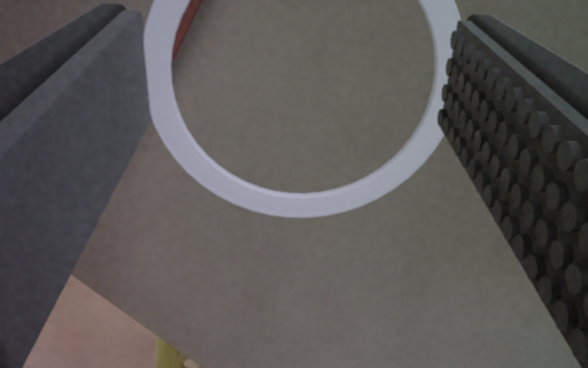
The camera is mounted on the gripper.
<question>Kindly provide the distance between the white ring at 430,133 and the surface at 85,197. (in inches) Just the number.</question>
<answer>2.6</answer>
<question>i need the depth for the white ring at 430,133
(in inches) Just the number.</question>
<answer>4.3</answer>
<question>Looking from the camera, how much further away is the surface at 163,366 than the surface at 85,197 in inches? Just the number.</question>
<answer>26.6</answer>
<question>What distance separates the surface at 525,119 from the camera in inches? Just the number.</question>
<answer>2.7</answer>
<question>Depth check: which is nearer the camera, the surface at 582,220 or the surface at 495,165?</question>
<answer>surface at 582,220</answer>
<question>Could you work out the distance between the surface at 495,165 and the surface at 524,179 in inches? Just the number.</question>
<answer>0.3</answer>
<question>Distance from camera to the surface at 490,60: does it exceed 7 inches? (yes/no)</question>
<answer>no</answer>
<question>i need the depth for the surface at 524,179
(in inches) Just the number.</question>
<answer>2.8</answer>
